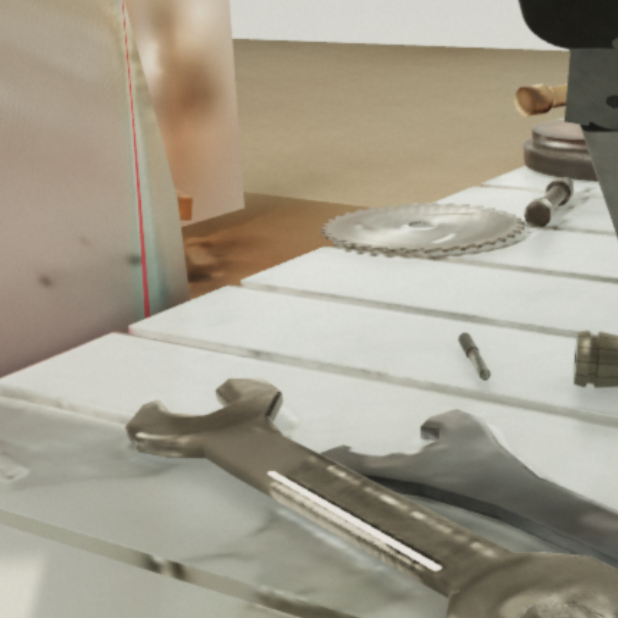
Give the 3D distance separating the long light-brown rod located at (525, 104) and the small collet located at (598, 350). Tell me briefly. ~69.4 cm
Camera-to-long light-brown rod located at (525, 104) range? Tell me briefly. It's about 121.2 cm away.
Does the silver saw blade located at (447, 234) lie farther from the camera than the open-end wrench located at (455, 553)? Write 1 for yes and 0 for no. 1
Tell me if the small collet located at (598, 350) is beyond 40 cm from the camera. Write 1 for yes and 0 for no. 1
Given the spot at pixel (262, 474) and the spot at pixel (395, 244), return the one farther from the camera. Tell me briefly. The spot at pixel (395, 244) is the more distant one.
